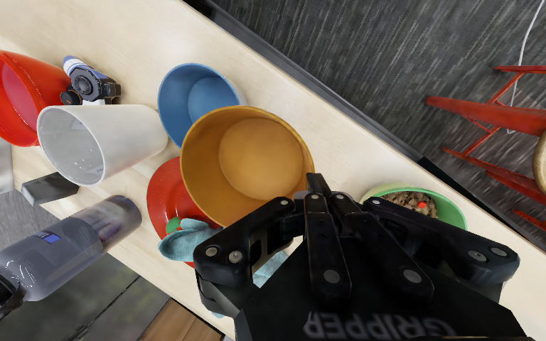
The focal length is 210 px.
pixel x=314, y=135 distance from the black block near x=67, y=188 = 52.3 centimeters
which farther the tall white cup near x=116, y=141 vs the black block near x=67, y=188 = The black block
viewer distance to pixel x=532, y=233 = 112.5 centimeters
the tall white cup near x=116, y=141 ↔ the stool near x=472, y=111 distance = 100.1 centimeters
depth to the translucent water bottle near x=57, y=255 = 30.3 centimeters
